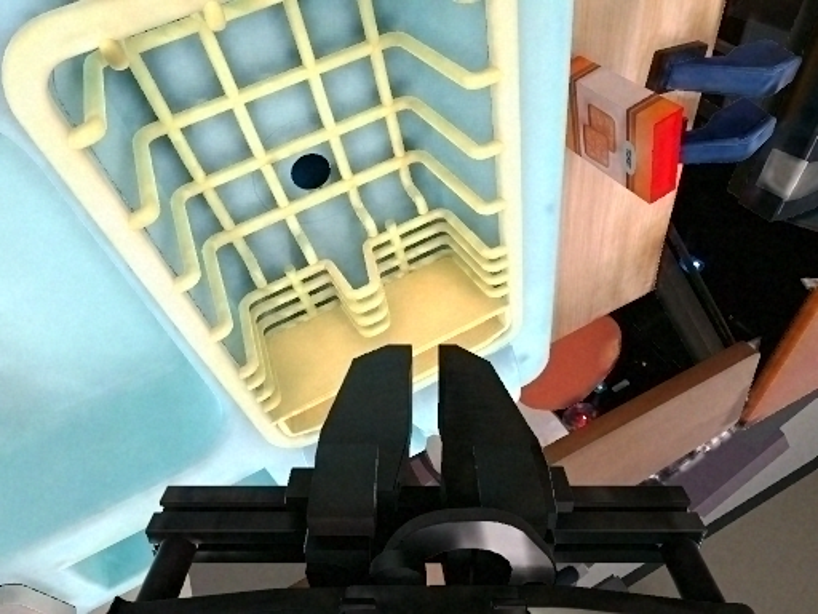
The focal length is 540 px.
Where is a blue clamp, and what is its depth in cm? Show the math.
Pixel: (748, 71)
Opposite edges: (650, 64), (797, 69)
Apparent size = √((797 − 650)² + (69 − 64)²) = 147 px
True size ≈ 7.8 cm
Distance from the camera = focal length × true size ÷ apparent size = 540 × 7.8 ÷ 147 = 28.7 cm
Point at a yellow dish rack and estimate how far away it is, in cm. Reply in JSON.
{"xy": [451, 293], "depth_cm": 24.9}
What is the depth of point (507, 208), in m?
0.20
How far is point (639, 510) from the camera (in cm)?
10.2
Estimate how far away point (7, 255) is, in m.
0.20
